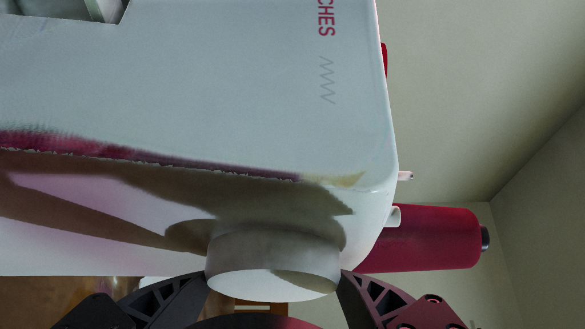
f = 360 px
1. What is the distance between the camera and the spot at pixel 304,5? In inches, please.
7.0 inches.
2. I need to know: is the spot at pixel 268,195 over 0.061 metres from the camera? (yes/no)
Yes.
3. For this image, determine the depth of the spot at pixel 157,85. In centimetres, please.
13.3 centimetres.
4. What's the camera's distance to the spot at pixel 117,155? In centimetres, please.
11.8 centimetres.
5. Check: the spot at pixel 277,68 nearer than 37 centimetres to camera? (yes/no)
Yes.
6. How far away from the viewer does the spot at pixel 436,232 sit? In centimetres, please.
24.9 centimetres.
